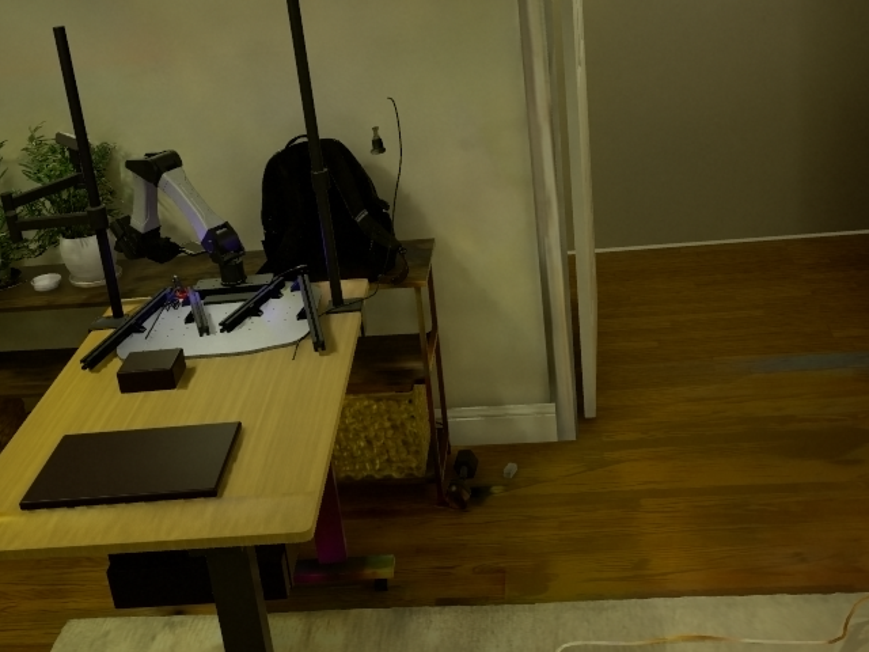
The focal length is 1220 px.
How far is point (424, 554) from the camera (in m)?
3.56
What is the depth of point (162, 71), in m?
3.69
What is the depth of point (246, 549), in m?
2.21
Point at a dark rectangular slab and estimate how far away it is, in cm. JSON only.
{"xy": [120, 458], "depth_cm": 232.7}
